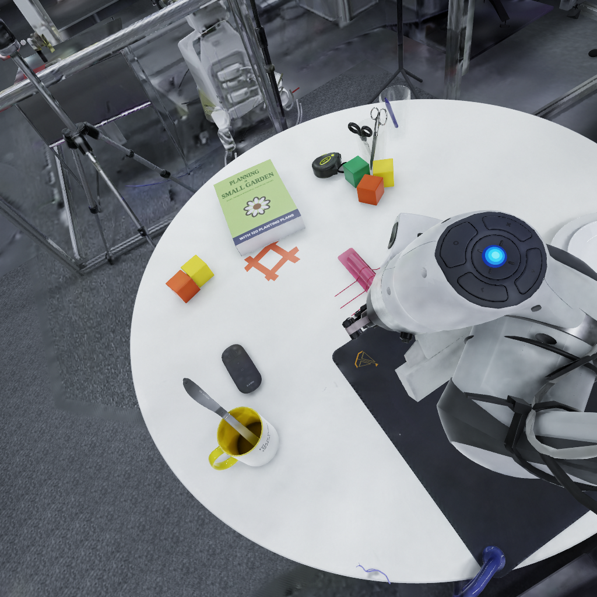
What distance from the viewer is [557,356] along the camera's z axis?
0.942 feet

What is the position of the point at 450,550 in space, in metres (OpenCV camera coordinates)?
(0.226, 0.373, 0.585)

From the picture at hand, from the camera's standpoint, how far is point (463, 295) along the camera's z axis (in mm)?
265

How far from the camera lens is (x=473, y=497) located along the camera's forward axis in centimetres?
61.1

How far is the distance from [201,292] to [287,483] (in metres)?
0.488

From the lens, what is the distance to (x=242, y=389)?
2.605ft

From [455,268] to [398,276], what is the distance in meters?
0.070

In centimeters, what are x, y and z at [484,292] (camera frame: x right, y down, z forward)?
(12.3, -0.4, 26.1)

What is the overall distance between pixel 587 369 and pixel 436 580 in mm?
452

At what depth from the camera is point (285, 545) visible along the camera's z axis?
2.101 feet

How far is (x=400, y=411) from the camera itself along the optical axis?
27.76 inches

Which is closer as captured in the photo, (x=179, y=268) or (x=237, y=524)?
(x=237, y=524)

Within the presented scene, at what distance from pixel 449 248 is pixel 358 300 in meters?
0.578

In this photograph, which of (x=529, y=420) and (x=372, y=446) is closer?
(x=529, y=420)

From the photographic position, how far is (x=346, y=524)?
0.635 m

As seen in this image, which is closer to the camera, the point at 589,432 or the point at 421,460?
the point at 589,432

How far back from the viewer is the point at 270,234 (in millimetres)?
974
